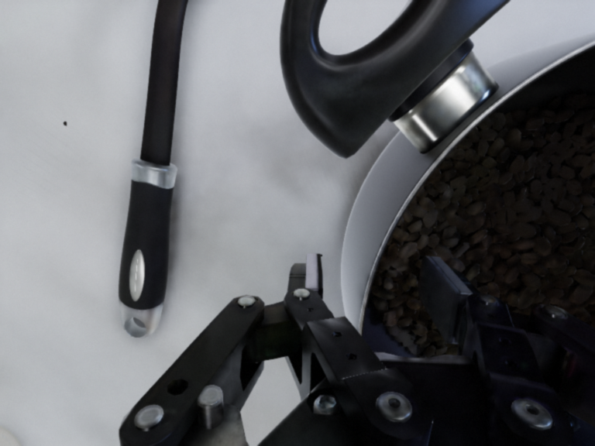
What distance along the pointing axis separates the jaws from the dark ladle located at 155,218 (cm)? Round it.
4 cm

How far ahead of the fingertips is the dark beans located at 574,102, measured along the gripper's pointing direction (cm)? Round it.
6 cm

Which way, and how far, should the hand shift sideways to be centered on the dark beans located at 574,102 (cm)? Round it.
12 cm right

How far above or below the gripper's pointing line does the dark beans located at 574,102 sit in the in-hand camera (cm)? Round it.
8 cm up

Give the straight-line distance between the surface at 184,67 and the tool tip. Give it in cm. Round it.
16 cm

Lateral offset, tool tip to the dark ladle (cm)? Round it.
12 cm left

